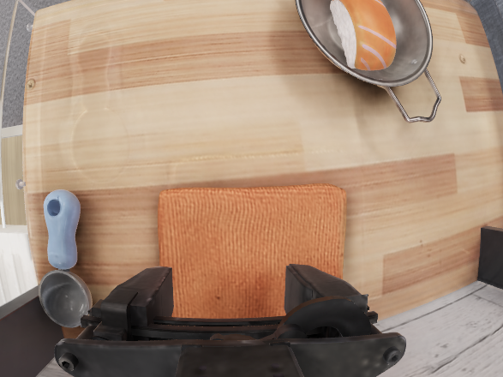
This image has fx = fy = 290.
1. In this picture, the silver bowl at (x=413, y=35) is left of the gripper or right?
right
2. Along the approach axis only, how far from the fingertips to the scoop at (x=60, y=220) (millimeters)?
15
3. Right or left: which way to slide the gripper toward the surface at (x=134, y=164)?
left
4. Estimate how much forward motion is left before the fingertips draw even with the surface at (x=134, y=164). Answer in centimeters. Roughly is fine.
3
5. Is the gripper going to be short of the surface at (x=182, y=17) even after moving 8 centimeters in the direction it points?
no
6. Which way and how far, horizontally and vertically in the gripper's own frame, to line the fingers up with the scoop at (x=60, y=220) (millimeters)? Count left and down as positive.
+92, -27
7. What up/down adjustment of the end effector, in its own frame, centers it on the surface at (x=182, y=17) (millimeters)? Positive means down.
-154
